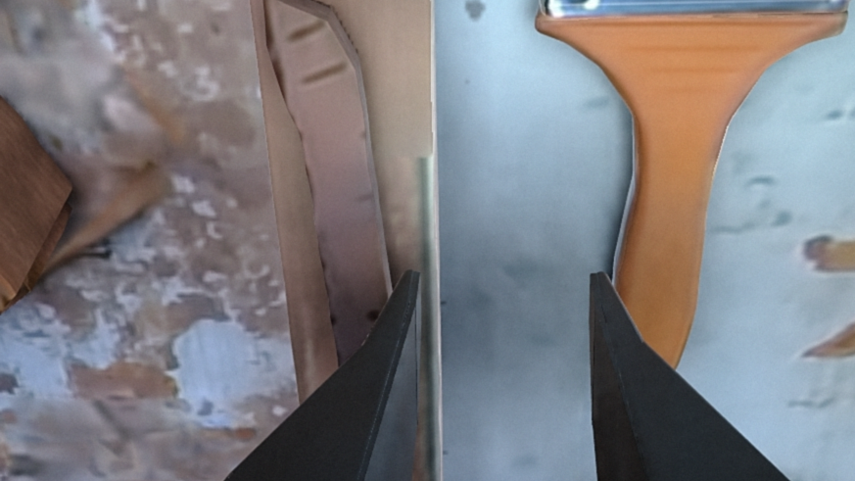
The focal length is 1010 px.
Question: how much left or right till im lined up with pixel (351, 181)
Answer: 3.0 centimetres to the left.

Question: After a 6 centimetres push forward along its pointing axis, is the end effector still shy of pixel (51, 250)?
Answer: No.

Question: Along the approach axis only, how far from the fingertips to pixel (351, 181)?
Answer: Approximately 0.5 centimetres.

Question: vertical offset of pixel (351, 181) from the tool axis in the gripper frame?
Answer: 3.0 centimetres up.

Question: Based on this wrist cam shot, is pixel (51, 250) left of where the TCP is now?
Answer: Yes.

